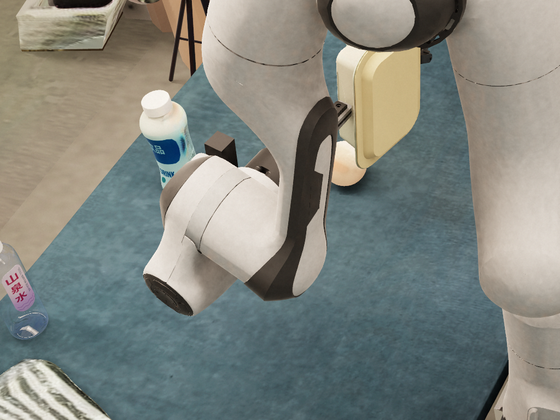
**Please tell me the depth of the food container at pixel 346,94 as seen from the camera. Use a full sentence.**
Relative to the camera, the food container at pixel 346,94 sits at a depth of 1576 mm.

**depth from camera for the spot at 225,13
Use a full sentence.**
The z-distance from the camera to the spot at 225,13 is 1133 mm.

**How far from the camera would you say the spot at 553,41 is? Use a full sentence.**
The estimated depth of the spot at 553,41 from the camera is 1090 mm.

**How far do you reckon the food container at pixel 346,94 is from the spot at 184,277? Use a full sentence.**
A string stretched from the food container at pixel 346,94 to the spot at 184,277 would measure 346 mm.

**Depth reading at the spot at 545,197? Use a full sentence.**
The spot at 545,197 sits 1166 mm from the camera.

**Is the spot at 444,26 nearer to the point the photo was taken from than the spot at 184,277?**
Yes

**what depth is the spot at 542,233 at
Use a full sentence.**
The estimated depth of the spot at 542,233 from the camera is 1168 mm.

**Give the depth of the spot at 559,89 relative to the camera. Use a full sentence.**
The camera's distance to the spot at 559,89 comes out to 1120 mm.

